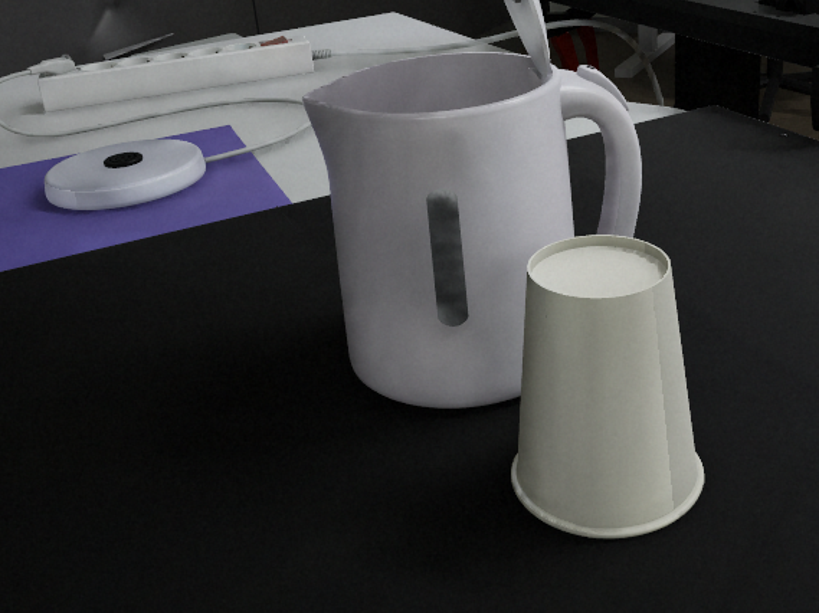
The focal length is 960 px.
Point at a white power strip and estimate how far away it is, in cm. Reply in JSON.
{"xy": [267, 58], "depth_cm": 120.8}
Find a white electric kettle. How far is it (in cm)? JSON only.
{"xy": [475, 170], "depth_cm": 44.9}
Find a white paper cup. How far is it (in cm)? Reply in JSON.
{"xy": [625, 482], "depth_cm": 39.5}
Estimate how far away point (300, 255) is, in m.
0.69
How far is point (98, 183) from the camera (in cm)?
82.7
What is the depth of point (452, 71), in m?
0.55
